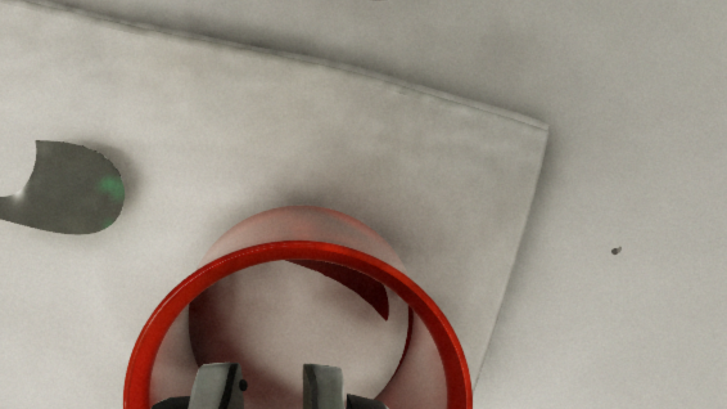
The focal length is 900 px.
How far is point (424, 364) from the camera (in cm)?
27.9
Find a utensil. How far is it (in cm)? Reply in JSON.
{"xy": [75, 193], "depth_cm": 29.1}
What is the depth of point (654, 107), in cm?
29.8
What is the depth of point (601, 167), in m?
0.30
